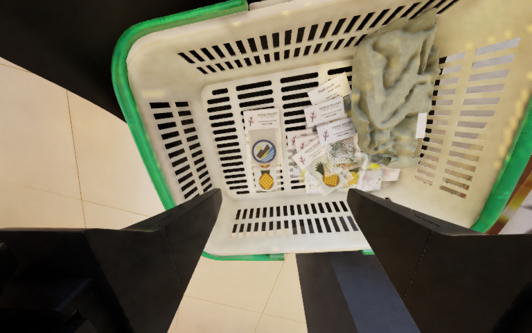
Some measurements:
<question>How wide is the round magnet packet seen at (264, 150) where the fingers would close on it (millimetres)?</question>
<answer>63 mm</answer>
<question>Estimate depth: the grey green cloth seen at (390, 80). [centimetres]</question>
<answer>20.5 cm</answer>
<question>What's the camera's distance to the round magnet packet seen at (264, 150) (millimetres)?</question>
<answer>284 mm</answer>
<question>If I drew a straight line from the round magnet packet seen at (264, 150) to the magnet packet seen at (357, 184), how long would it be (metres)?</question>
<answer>0.187 m</answer>
